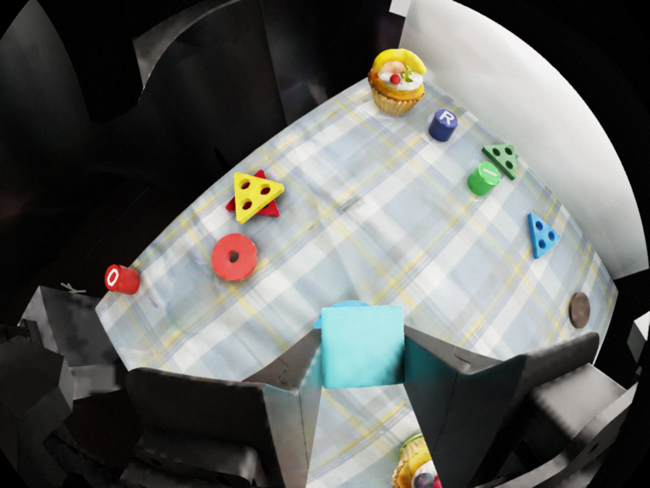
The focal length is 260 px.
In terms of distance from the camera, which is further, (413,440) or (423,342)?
(413,440)

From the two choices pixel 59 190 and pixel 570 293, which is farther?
pixel 59 190

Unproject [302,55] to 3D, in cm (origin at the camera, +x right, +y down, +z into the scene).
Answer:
(-5.6, -46.4, 53.6)

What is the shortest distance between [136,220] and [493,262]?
138.2 cm

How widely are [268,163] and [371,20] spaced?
0.438 metres

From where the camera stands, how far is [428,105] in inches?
11.33

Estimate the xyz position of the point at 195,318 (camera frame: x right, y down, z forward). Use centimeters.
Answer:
(-12.2, 6.9, 22.1)

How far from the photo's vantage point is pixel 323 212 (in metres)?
0.246

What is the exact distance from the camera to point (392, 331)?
89mm

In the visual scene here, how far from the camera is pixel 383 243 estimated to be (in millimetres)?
239

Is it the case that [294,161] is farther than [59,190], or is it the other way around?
[59,190]

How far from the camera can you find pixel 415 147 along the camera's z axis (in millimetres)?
269

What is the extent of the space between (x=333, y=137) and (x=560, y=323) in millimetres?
340

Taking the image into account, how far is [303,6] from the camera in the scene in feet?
1.315

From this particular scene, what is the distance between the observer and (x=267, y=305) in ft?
0.736

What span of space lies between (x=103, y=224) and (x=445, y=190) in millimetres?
1548

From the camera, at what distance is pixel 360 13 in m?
0.404
